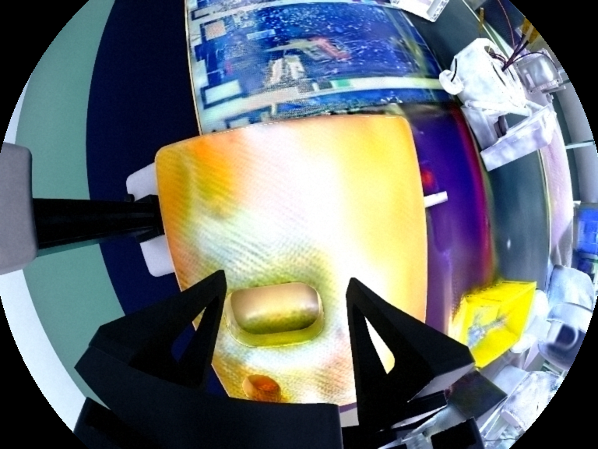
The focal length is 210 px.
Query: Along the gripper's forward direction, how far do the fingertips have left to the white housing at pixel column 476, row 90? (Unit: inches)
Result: 6.0 inches.
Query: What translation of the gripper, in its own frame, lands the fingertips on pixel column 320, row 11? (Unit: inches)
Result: 1.6 inches right; 11.0 inches up; 9.7 inches forward.
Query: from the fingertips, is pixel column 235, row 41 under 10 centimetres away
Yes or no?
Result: No.
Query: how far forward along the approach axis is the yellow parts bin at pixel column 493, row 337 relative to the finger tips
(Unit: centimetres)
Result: 2.0 centimetres.
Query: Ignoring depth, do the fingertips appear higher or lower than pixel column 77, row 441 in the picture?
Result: Higher.
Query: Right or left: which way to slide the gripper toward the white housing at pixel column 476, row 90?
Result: Right.
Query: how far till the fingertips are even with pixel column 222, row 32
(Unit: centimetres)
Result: 21.2 centimetres.
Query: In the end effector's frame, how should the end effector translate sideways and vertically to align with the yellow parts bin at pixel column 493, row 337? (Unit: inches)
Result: 14.1 inches right; 8.0 inches down.
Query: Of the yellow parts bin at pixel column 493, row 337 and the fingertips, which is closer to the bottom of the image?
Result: The yellow parts bin at pixel column 493, row 337.
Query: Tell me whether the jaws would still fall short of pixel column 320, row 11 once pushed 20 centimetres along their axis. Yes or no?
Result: Yes.
